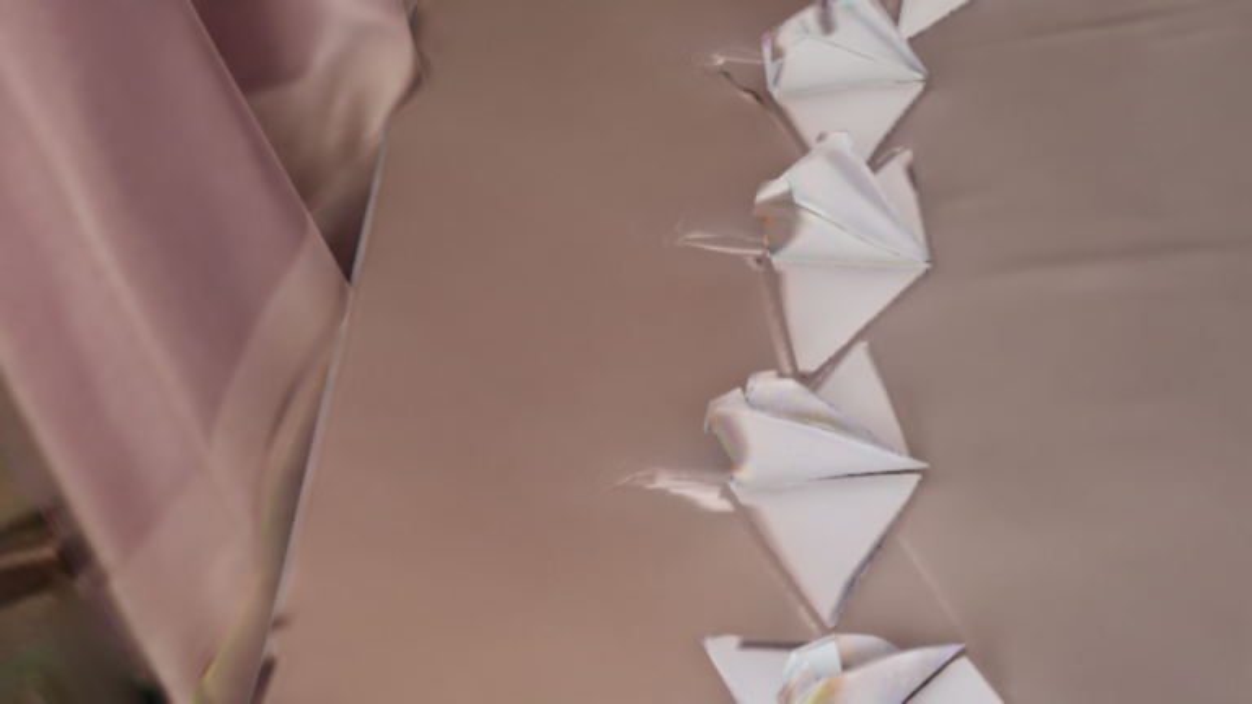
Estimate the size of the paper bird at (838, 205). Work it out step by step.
Physical span ≈ 6.9 cm
Edge pixels: (818, 137), (872, 319)
Apparent span = √((872 − 818)² + (319 − 137)²) = 190 px
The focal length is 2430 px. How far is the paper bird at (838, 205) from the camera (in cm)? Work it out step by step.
Distance = focal length × physical span / apparent span = 2430 × 6.9 / 190 = 88.2 cm
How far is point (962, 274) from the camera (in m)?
0.885
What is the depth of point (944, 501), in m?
0.795
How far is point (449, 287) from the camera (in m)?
0.977
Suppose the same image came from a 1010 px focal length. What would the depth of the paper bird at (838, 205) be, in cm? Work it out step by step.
Distance = focal length × physical span / apparent span = 1010 × 6.9 / 190 = 36.7 cm
